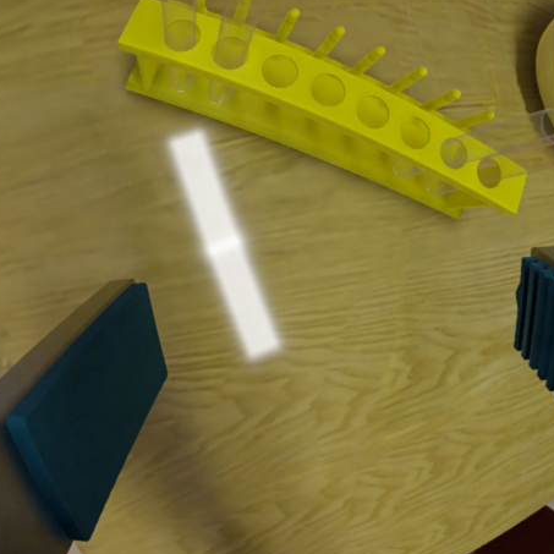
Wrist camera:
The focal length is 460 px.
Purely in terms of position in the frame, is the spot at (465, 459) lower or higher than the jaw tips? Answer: In the frame, the spot at (465, 459) appears lower than the jaw tips.
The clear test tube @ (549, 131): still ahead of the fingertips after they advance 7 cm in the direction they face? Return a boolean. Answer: true
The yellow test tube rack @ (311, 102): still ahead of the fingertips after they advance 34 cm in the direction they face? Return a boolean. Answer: false
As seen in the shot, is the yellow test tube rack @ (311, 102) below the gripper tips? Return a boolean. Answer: False.
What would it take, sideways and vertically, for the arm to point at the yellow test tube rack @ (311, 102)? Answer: The move is 0.6 cm to the left and 5.1 cm up.
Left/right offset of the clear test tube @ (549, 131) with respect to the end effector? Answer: For the clear test tube @ (549, 131): 12.1 cm to the right.
